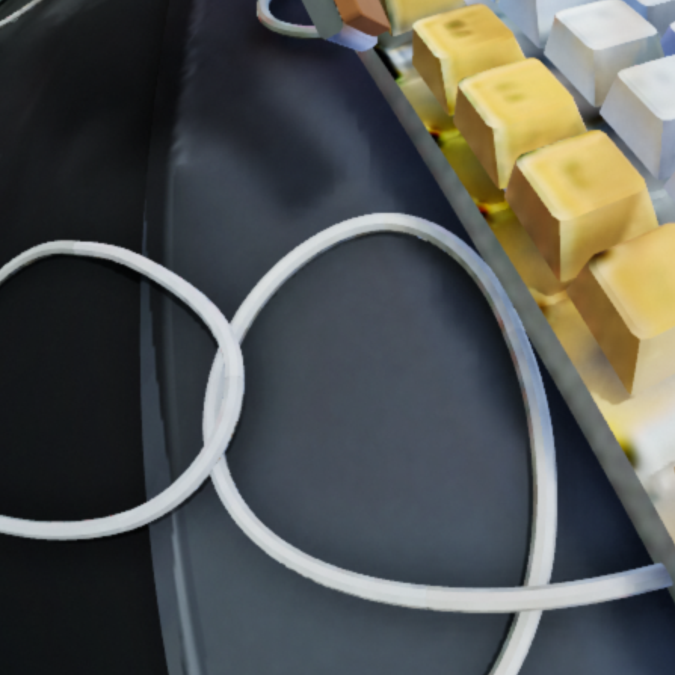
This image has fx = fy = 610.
What distance is the white keyboard cable at pixel (633, 582) from the camera at? Answer in a sentence.
The camera is 0.074 m from the white keyboard cable at pixel (633, 582).
Point (618, 104) is it farther from camera than point (255, 35)? (yes/no)
No
Give me the range from the camera to point (645, 589). Tell me briefly.
0.074 m, roughly.
Point (624, 95) — depth? Tell me briefly.
Estimated at 0.079 m.
In this image, is point (557, 408) over 0.19 m away from the camera? (yes/no)
No
Quick check: how far is point (618, 104) from the white keyboard cable at pixel (633, 582)? Answer in a sentence.
It comes to 0.071 m.
Looking at this photo, what's the depth of point (201, 512)? Tell me briefly.
Maybe 0.110 m.
